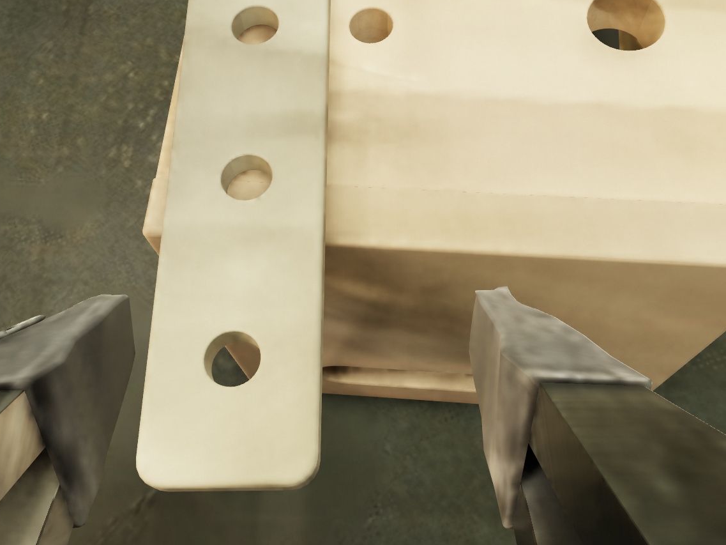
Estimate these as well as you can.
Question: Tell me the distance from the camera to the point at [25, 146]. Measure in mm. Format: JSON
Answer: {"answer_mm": 314}

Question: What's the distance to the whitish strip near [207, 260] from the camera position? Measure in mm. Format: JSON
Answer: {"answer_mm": 143}

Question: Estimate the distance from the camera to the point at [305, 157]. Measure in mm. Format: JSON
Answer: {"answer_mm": 150}

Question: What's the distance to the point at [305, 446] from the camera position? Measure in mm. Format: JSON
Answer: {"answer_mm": 130}

